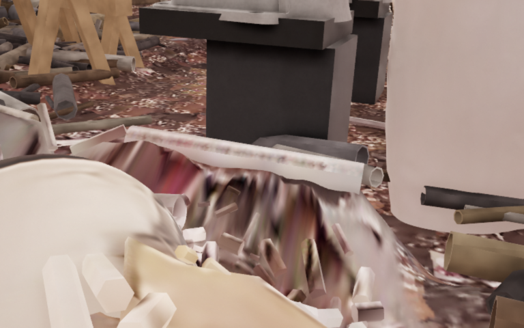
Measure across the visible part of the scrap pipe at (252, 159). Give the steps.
Physical span ≈ 19.5 cm
Opposite edges: (124, 137), (362, 179)
Span in pixels = √((362 − 124)² + (179 − 137)²) = 242 px
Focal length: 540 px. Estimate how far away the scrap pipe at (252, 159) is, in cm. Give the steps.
Distance = focal length × physical span / span in pixels = 540 × 19.5 / 242 = 43.5 cm
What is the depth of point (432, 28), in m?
0.438
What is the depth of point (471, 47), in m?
0.435
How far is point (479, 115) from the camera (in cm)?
45.5
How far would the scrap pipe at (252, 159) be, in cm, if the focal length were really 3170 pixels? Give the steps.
Distance = focal length × physical span / span in pixels = 3170 × 19.5 / 242 = 255.4 cm
